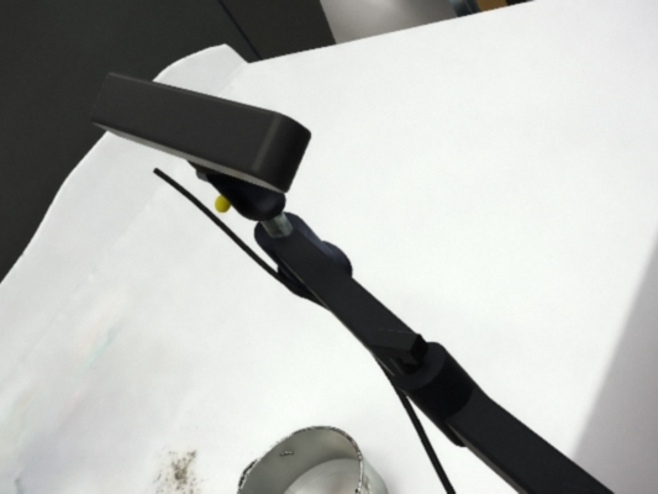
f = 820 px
estimated 3D distance, point column 140, row 451 to point column 646, row 452 - 19.8 inches
point column 366, row 129 distance from lens - 43.2 inches
foreground pick, point column 115, row 345 vs point column 140, row 451 - point column 140, row 451
Euclidean distance point column 115, row 345 to point column 454, row 419 - 30.8 inches
proximity winner point column 454, row 419 vs point column 332, row 187 - point column 454, row 419
sensor-to-point column 646, row 452 distance - 25.7 inches
